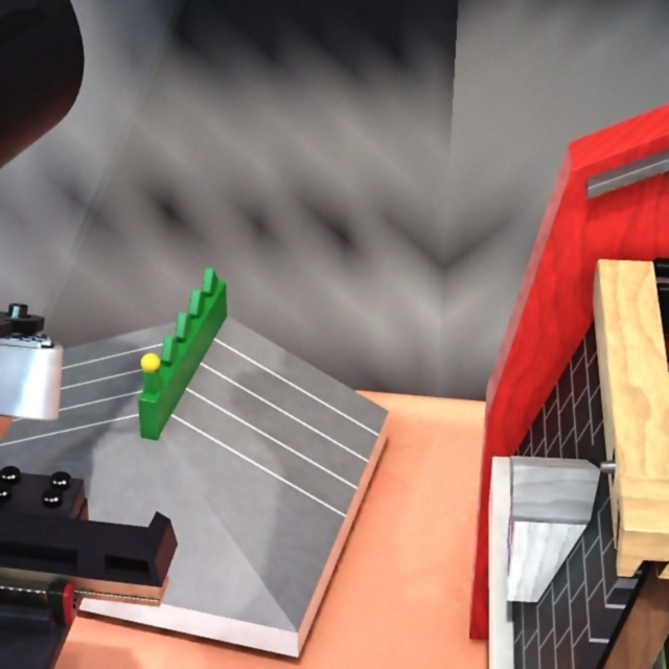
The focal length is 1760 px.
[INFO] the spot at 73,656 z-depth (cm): 54
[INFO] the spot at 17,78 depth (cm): 41
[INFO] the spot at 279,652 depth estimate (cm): 53
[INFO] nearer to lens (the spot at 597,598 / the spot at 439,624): spot at 597,598
